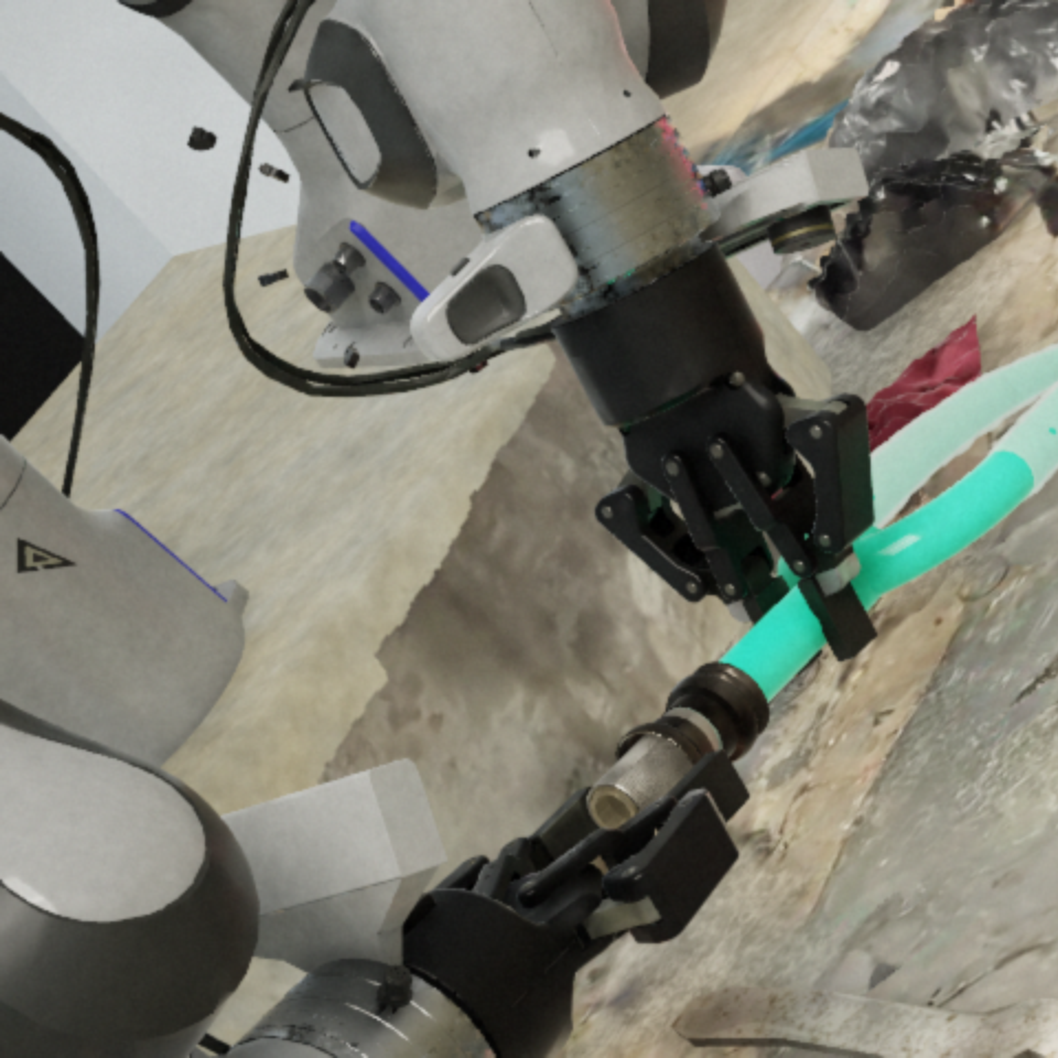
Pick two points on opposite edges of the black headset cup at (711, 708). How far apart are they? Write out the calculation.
Physical size ~ 3.7 cm
Edges: (675, 685), (755, 738)
Size in the image = sqrt((755 - 675)**2 + (738 - 685)**2) = 96 px
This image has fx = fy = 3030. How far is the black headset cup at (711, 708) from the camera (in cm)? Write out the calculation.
Distance from the camera = focal length * physical size / size in the image = 3030 * 3.7 / 96 = 116.8 cm
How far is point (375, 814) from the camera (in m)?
0.965
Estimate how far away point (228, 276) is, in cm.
125.4
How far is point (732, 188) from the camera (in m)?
1.251
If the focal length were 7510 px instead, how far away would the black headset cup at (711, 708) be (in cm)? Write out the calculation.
Distance from the camera = focal length * physical size / size in the image = 7510 * 3.7 / 96 = 289.4 cm
